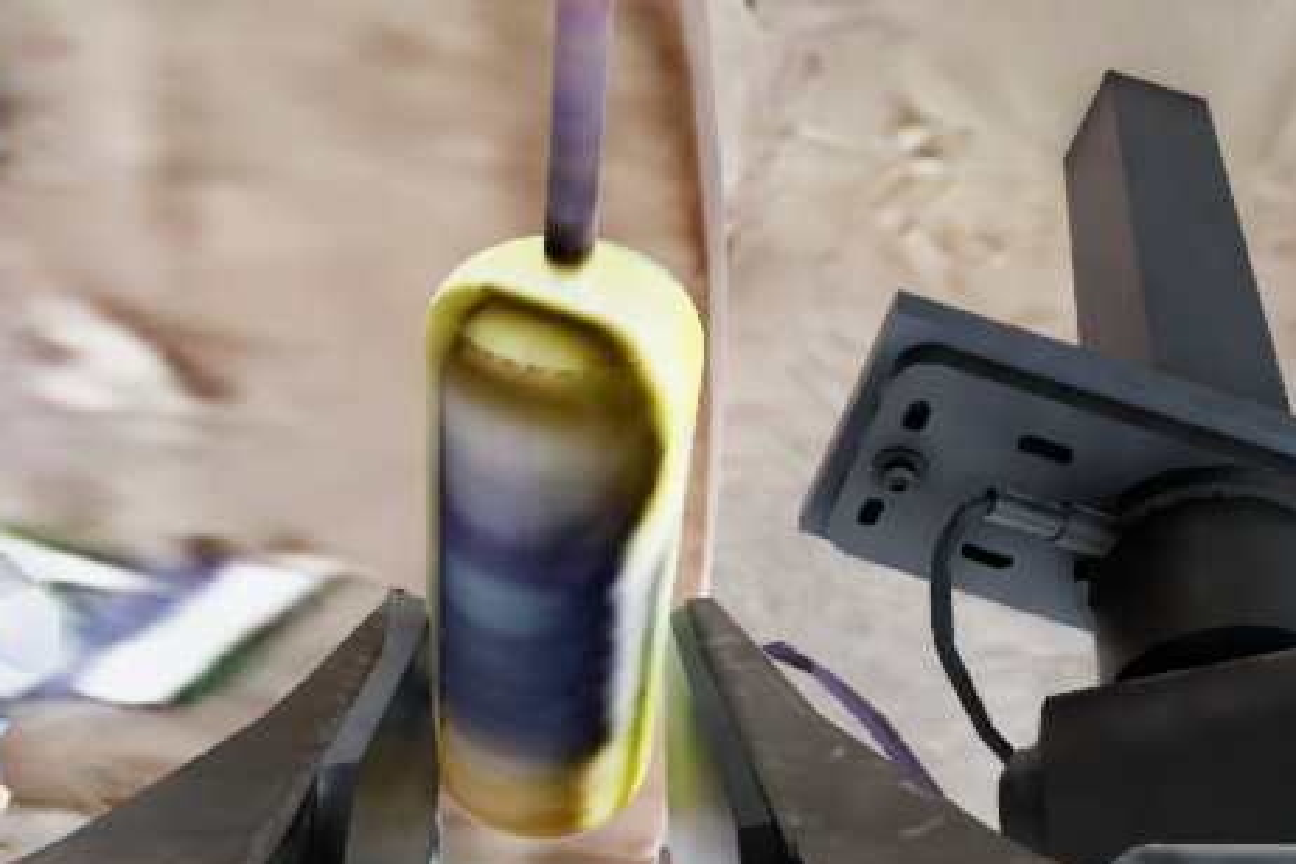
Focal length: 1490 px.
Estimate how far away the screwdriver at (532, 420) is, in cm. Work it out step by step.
Actual span ≈ 2.2 cm
Endpoints: (424, 420), (694, 420)
Apparent span = 694 - 424 = 270 px
Depth = focal length · actual span / apparent span = 1490 · 2.2 / 270 = 12.1 cm
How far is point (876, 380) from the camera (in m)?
0.406
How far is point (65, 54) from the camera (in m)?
0.185
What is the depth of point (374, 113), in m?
0.181
